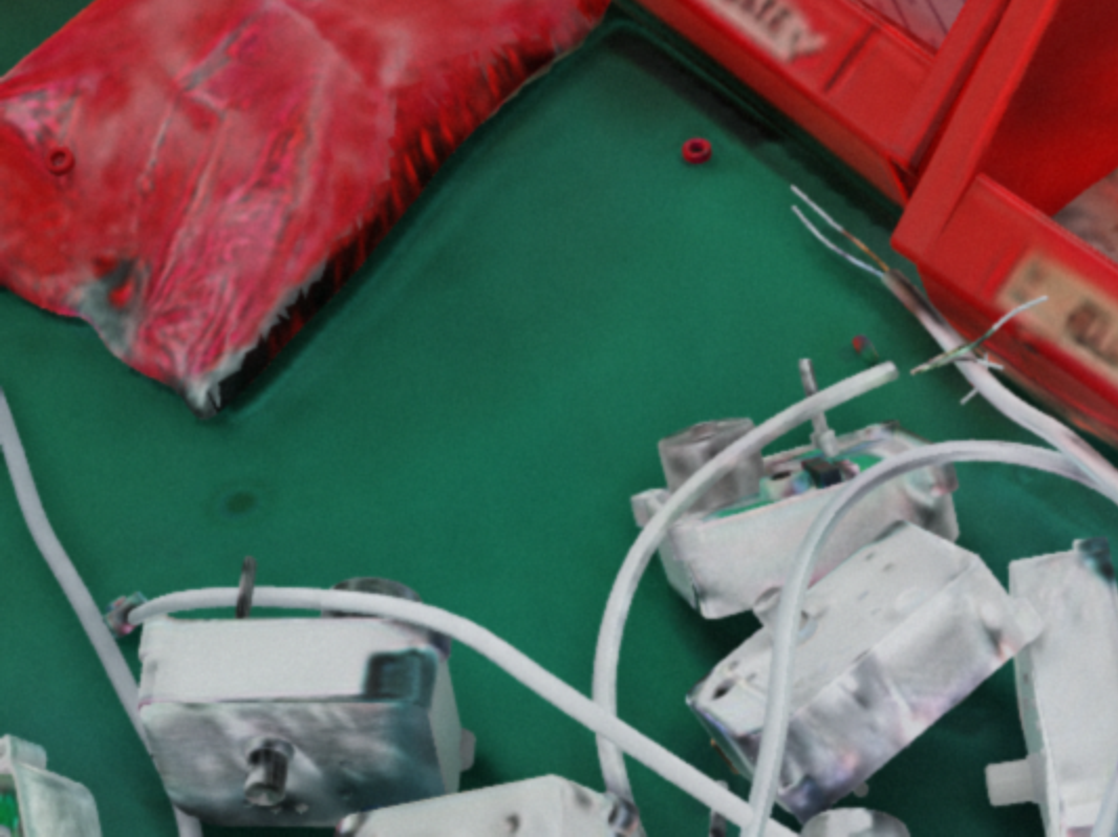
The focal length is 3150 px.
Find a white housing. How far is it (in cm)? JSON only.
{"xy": [382, 682], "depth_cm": 68.3}
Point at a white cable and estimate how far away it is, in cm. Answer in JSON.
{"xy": [619, 611], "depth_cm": 70.6}
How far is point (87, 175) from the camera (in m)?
0.838
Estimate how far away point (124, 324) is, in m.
0.822
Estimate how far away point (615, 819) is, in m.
0.660
